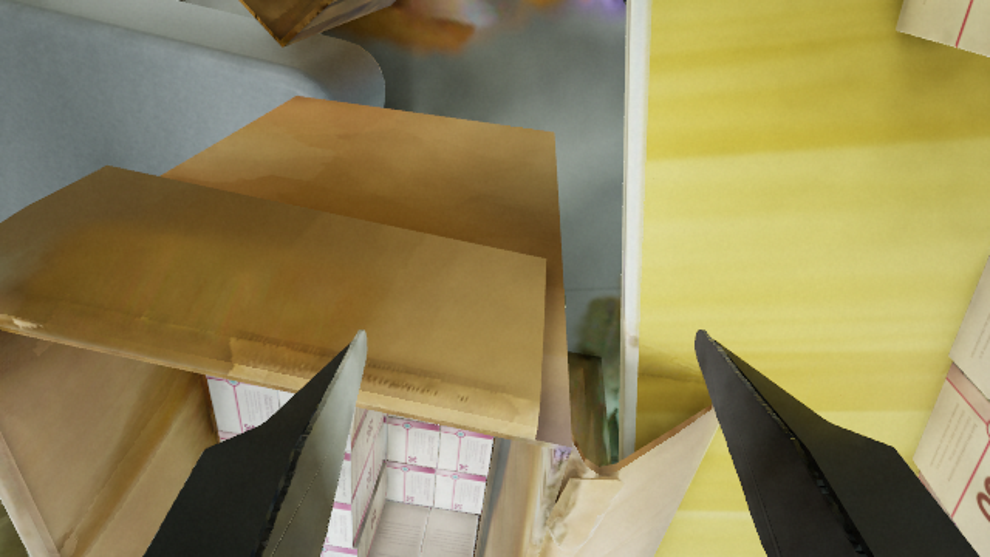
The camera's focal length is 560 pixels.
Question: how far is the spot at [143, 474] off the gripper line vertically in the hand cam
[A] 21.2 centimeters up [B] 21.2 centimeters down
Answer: B

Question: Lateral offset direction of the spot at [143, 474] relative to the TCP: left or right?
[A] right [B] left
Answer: B

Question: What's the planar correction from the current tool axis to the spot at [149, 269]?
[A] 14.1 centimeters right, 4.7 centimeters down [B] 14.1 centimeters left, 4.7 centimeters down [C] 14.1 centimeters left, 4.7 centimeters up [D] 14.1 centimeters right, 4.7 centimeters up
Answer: B

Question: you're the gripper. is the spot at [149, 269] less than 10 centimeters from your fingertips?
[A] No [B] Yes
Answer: A

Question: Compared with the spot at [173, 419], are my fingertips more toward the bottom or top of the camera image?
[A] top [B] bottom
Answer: A

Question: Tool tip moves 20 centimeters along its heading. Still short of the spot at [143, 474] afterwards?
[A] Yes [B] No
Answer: B

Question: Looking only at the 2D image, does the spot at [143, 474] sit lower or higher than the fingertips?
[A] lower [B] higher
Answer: A

